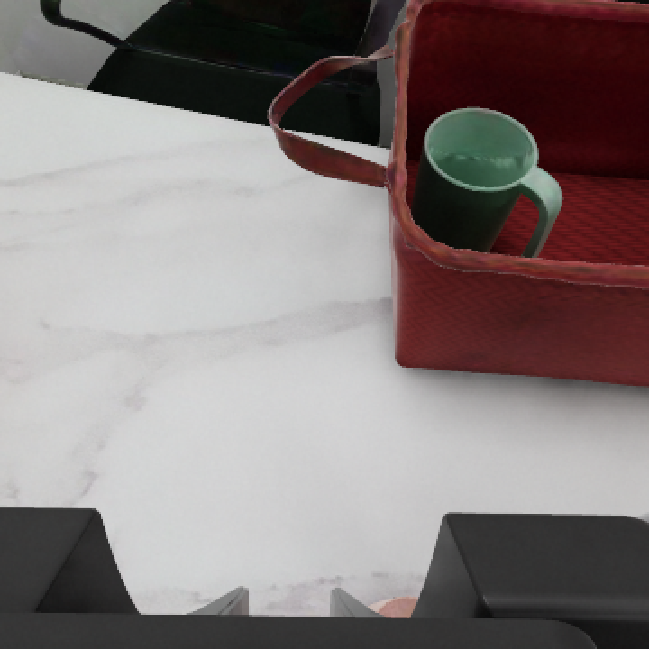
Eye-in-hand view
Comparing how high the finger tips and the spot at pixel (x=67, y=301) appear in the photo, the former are lower.
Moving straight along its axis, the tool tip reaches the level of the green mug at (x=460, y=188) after 292 mm.
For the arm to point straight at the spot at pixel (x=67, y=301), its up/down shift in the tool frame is 43 mm down.
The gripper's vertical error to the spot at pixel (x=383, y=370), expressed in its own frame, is 84 mm down.
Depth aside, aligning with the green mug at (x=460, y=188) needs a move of 116 mm right and 65 mm up.
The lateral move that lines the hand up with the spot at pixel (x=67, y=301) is 211 mm left.
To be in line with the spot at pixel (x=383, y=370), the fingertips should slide 67 mm right.
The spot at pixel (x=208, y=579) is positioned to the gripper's left.
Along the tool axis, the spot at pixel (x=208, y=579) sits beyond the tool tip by 169 mm.
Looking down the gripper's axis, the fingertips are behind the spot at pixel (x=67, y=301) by 345 mm.
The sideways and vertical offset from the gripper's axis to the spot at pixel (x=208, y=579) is 65 mm left and 183 mm down.
